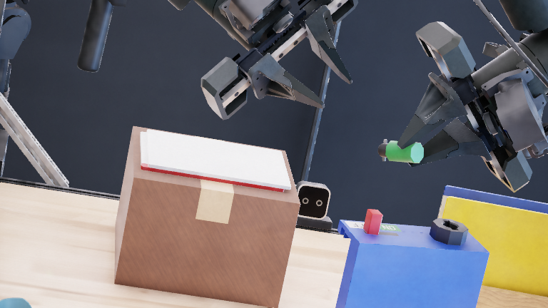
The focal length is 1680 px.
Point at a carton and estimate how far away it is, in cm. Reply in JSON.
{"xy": [224, 246], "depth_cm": 183.9}
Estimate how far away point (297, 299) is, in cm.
190.8
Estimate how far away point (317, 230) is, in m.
2.139
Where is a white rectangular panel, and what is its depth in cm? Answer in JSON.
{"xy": [170, 157], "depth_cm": 186.7}
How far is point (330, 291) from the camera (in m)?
1.950
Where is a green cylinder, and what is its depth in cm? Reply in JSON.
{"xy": [394, 154], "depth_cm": 163.8}
